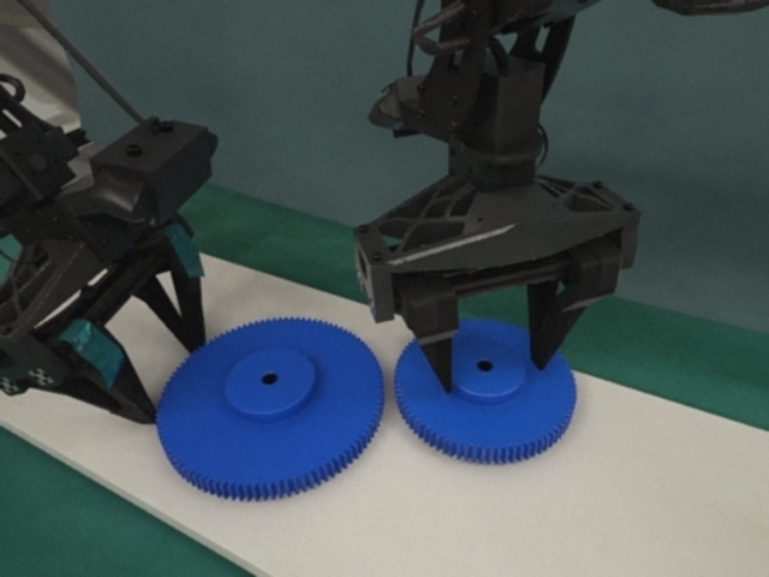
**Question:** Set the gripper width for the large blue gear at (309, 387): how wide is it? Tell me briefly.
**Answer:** Roughly 146 millimetres.

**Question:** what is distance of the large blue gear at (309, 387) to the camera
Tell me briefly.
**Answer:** The camera is 357 millimetres from the large blue gear at (309, 387).

